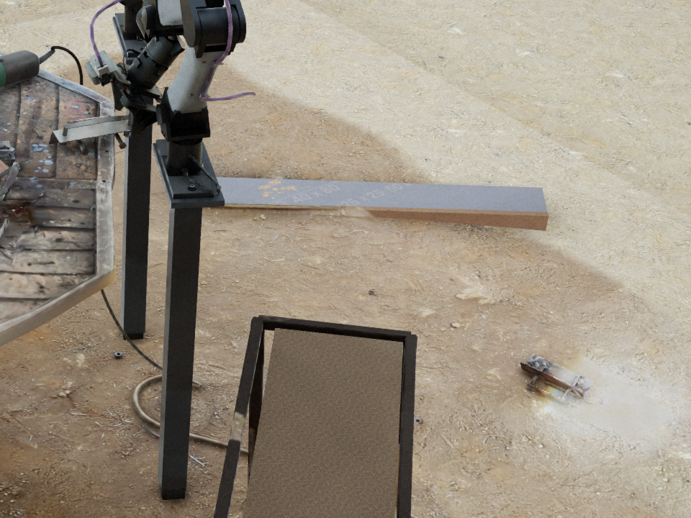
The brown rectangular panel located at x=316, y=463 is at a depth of 268 cm.
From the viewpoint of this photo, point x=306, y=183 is 445 cm away.
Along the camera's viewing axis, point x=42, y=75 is 322 cm out.
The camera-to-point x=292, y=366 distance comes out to 292 cm.
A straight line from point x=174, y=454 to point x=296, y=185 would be 139 cm long.
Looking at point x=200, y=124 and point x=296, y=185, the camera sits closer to point x=200, y=124.
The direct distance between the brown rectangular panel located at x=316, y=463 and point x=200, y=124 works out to 65 cm.
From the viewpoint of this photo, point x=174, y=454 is 320 cm away.
